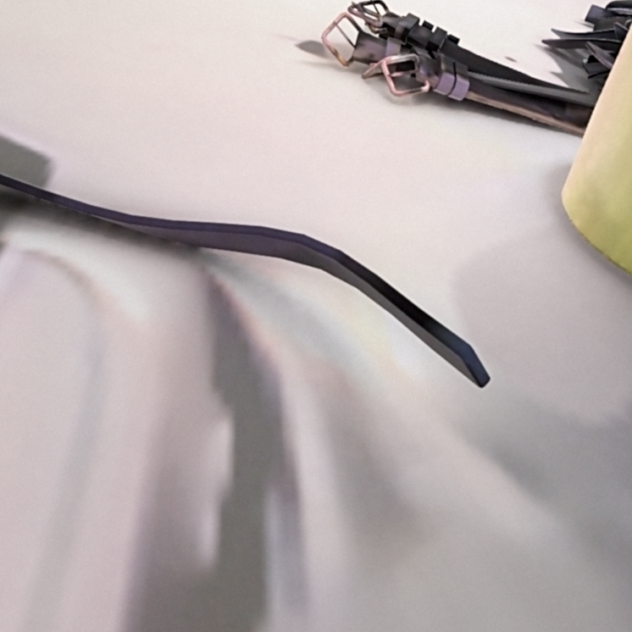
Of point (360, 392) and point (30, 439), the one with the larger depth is point (360, 392).
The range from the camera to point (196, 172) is 18.7cm.
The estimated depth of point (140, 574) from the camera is 9.1cm.
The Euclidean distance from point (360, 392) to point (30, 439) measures 7.4cm.
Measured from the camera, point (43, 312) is 13.0cm away.
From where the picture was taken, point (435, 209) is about 19.7cm away.
